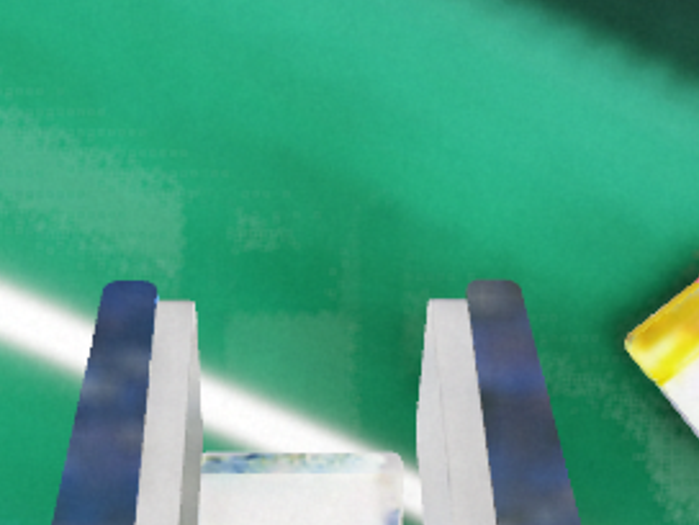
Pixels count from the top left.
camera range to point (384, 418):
168mm
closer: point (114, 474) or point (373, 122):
point (114, 474)
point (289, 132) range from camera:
163mm
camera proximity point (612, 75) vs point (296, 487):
point (296, 487)
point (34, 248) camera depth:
163mm
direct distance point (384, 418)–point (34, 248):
46mm
